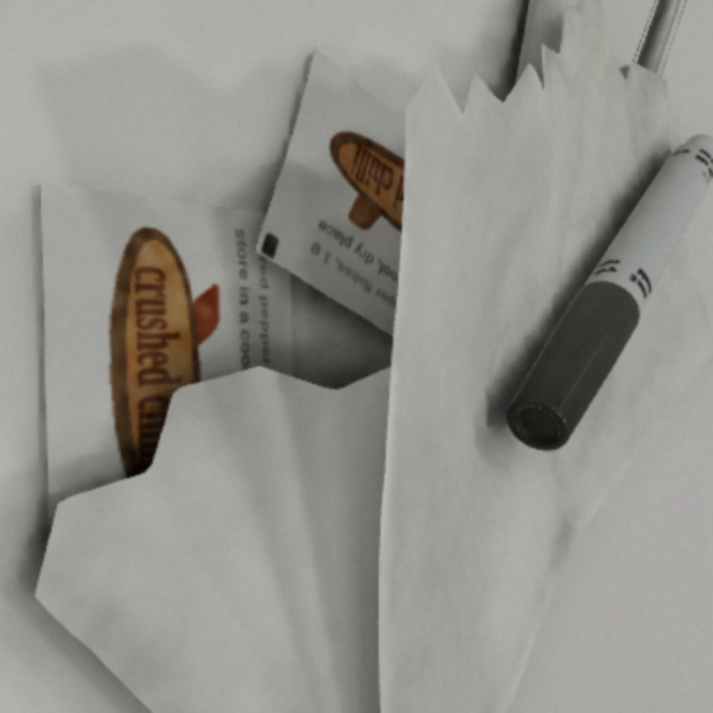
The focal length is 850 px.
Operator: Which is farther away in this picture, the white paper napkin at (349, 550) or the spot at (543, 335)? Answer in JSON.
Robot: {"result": "spot at (543, 335)"}
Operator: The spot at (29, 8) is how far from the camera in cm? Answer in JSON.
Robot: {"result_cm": 12.8}
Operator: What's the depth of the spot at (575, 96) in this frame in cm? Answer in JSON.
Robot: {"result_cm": 20.0}
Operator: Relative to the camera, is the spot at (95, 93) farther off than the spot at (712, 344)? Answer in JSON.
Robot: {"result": false}
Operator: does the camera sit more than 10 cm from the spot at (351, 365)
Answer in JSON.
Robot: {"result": true}
